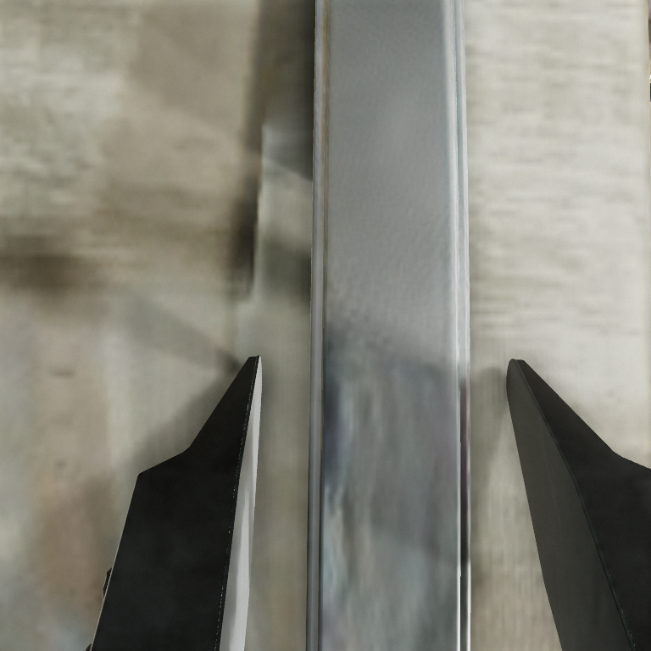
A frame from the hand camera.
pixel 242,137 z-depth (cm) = 13.0
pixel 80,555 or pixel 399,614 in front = pixel 399,614
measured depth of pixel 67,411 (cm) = 12.7
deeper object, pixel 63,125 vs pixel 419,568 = pixel 63,125
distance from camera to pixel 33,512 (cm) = 12.6
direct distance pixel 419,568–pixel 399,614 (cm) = 0.7
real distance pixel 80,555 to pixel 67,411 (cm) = 2.4
